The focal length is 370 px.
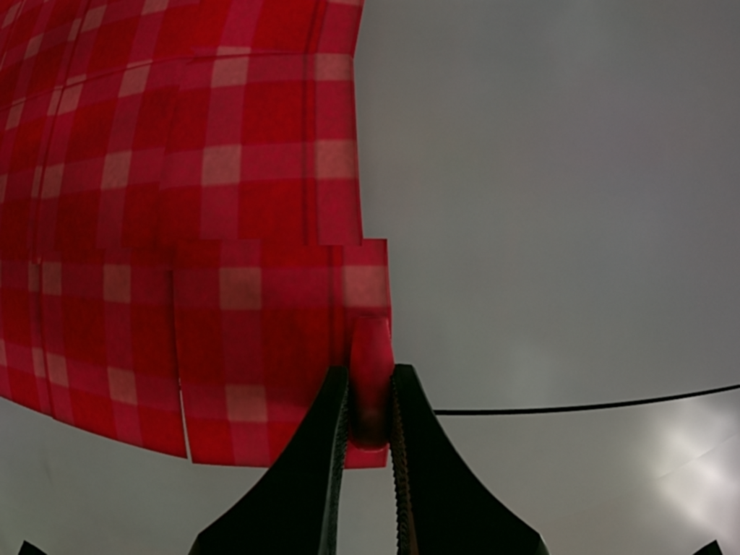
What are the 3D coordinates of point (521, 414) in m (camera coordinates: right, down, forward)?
(0.081, 0.073, 0.180)

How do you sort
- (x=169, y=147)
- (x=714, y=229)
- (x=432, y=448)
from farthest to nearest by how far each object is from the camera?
1. (x=714, y=229)
2. (x=169, y=147)
3. (x=432, y=448)

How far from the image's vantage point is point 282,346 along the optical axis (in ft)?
0.39

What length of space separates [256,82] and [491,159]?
0.12 meters

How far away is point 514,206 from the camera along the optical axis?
180mm

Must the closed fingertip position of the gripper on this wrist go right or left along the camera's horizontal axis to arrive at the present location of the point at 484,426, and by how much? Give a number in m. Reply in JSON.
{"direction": "right", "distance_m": 0.061}

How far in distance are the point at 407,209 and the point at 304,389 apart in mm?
105

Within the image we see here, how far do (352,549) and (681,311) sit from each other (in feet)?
0.83

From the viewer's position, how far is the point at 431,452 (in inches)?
2.79

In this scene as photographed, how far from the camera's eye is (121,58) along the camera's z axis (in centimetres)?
11.9

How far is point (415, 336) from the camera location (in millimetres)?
184

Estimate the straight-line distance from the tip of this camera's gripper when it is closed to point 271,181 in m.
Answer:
0.07

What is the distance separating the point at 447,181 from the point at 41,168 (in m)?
0.20

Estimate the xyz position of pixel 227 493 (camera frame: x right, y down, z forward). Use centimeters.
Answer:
(-8.9, 13.5, 19.5)

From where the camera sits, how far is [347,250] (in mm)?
120

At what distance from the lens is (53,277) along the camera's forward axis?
117mm

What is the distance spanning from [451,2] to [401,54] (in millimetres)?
53

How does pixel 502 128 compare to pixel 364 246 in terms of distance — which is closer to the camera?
pixel 364 246

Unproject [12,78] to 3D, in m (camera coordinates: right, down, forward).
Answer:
(-0.200, -0.112, 0.119)

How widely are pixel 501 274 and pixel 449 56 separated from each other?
125 millimetres

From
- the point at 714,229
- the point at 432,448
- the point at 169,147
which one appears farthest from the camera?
the point at 714,229

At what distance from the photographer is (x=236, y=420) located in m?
0.12

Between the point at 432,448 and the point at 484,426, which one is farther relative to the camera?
the point at 484,426

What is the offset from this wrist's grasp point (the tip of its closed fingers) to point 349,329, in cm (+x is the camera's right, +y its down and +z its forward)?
(-0.6, -1.7, 0.3)

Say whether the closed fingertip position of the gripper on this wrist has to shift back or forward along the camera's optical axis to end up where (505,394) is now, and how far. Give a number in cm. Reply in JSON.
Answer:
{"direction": "forward", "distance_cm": 6.9}

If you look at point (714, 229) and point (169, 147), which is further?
point (714, 229)

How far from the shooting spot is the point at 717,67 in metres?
0.17
